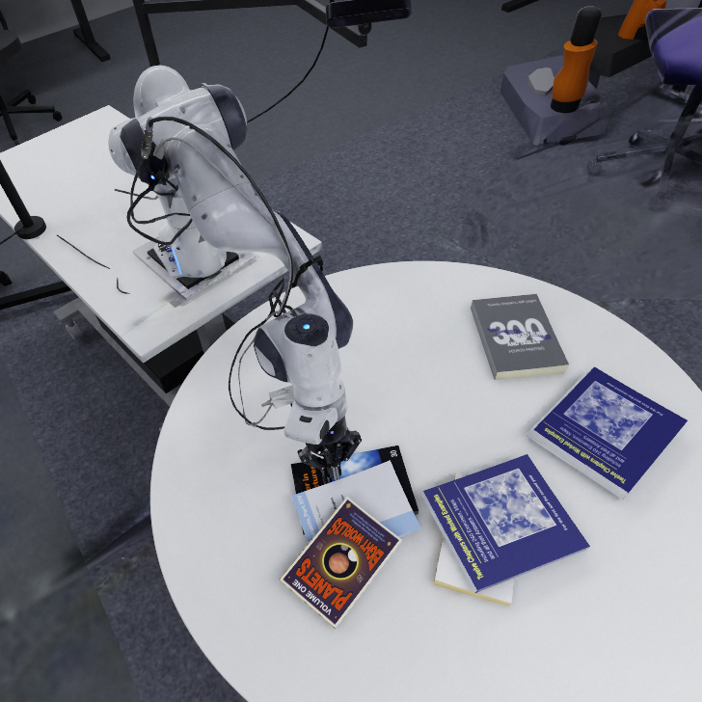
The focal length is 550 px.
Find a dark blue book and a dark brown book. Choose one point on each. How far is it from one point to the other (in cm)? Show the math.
Dark blue book: at (598, 439), depth ~ 109.4 cm
Dark brown book: at (352, 548), depth ~ 100.2 cm
Offset in the image plane ~ 53.6 cm
Depth offset = 109.4 - 100.2 = 9.2 cm
Total distance = sqrt(offset in the image plane**2 + depth offset**2) = sqrt(53.6**2 + 9.2**2) = 54.4 cm
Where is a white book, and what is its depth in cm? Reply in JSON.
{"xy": [444, 575], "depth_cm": 98.0}
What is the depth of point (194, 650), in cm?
167.8
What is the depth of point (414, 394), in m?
1.24
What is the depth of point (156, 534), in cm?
110.0
